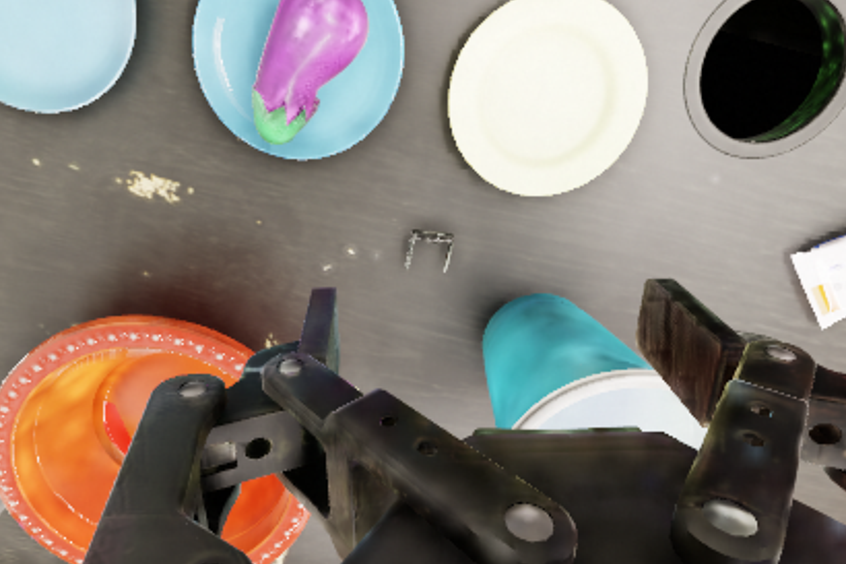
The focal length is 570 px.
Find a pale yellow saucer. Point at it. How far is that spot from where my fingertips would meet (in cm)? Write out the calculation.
Where the fingertips would meet: at (481, 296), depth: about 17.2 cm
Pale yellow saucer: at (531, 73), depth: about 28.1 cm
Ahead = object depth - fingertip depth = 28.1 - 17.2 = 10.9 cm
Right of the fingertips: about 4.7 cm
Down from the fingertips: about -10.5 cm
Total distance = sqrt(ahead^2 + right^2 + down^2) = sqrt(10.9^2 + 4.7^2 + (-10.5)^2) = 15.8 cm
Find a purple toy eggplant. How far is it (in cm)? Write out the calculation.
Location: (289, 60)
Opposite edges: (264, 47), (340, 72)
Apparent size = sqrt((340 - 264)^2 + (72 - 47)^2) = 80 px
Actual size: about 3.4 cm
Depth = focal length * actual size / apparent size = 570 * 3.4 / 80 = 24.2 cm
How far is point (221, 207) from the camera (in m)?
0.307
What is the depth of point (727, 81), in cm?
48.6
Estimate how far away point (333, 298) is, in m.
0.149
